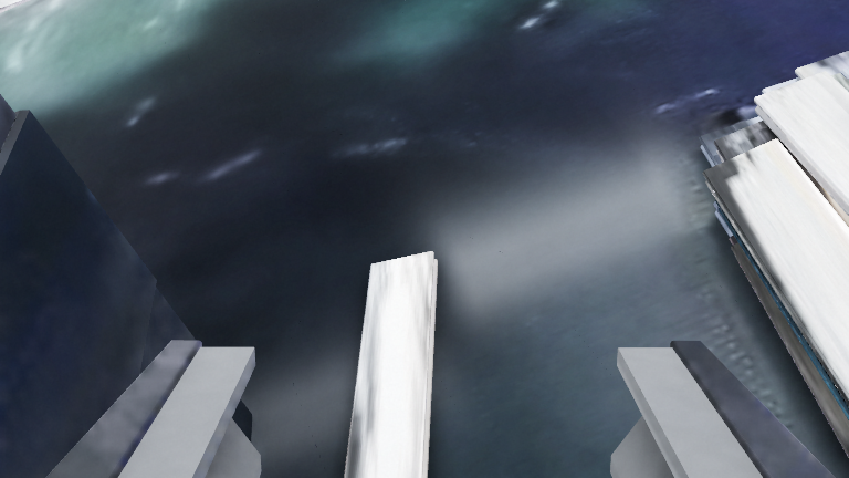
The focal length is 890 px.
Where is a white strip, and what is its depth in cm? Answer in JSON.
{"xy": [404, 308], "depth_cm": 33.6}
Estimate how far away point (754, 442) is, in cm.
9.6
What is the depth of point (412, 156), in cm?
42.0
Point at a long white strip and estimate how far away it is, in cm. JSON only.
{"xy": [772, 200], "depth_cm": 28.3}
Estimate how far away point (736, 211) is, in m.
0.286
